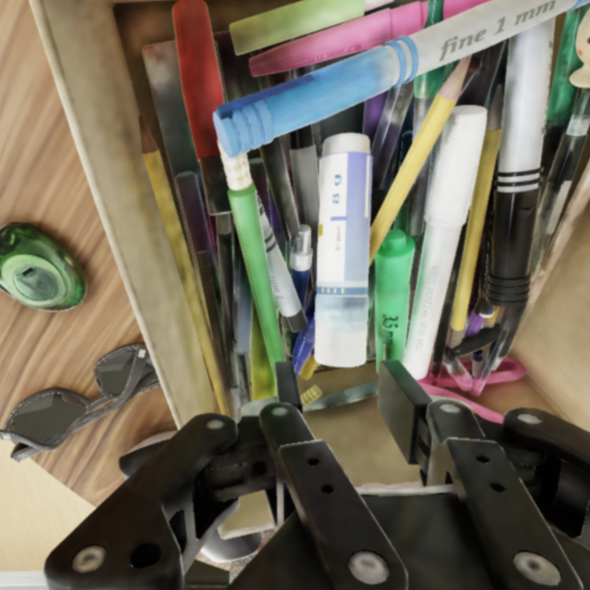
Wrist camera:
How much lateral travel brings the tool tip in line with the spot at column 362, row 314?
=> right 0.014 m
what's the forward distance to the white marker at column 458, row 156 from the fingertips along the tool axis
=> 0.027 m
How much space is there between your fingertips and the green correction tape dispenser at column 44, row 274?
=> 0.165 m
How much do I need to move up or down, in my own frame, to center the gripper on the glue stick at column 344, row 217?
=> up 0.062 m
Give me the in-plane correction for aiming the gripper at the pen at column 555, row 204.
=> right 0.102 m, then up 0.067 m
